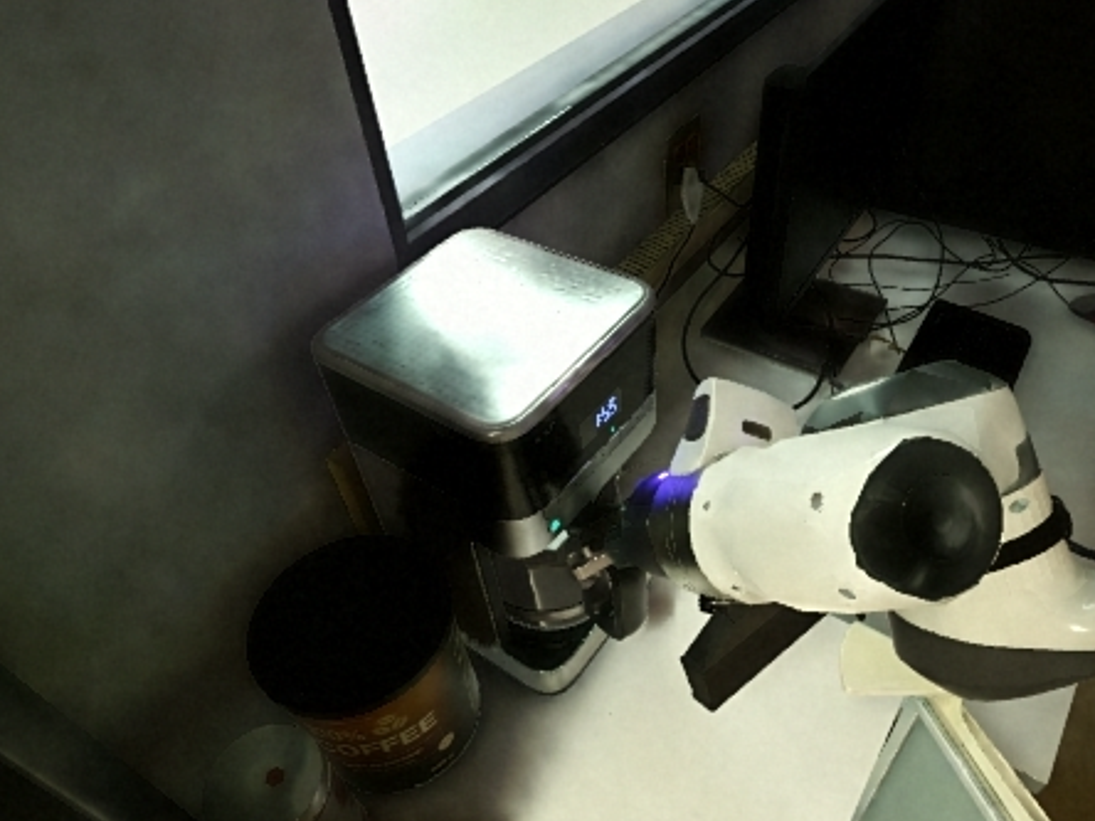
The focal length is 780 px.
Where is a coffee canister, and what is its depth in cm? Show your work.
Pixel: (361, 607)
Endpoints: (254, 675), (445, 579)
Span in the image = √((445 − 254)² + (675 − 579)²) = 214 px
Physical span ≈ 16.3 cm
Depth = focal length × physical span / span in the image = 780 × 16.3 / 214 = 59.4 cm
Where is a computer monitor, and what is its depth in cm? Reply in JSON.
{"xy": [844, 144], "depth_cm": 100.7}
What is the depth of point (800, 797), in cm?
67.5
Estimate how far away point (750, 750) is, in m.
0.706
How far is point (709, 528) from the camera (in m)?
0.413
